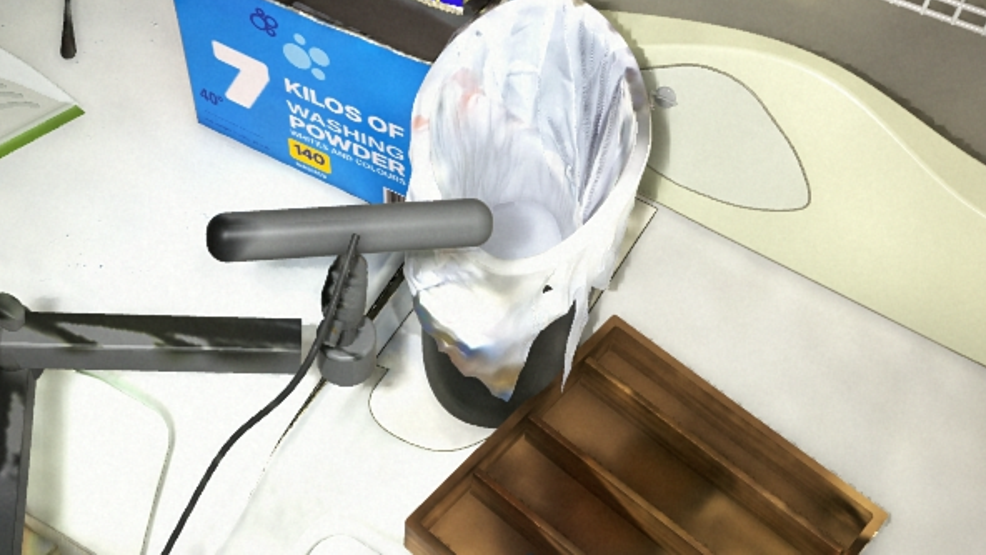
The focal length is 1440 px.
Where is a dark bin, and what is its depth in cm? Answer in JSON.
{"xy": [527, 112], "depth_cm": 127.7}
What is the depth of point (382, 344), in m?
1.321
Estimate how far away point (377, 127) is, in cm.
131.0
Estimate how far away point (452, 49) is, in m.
1.164
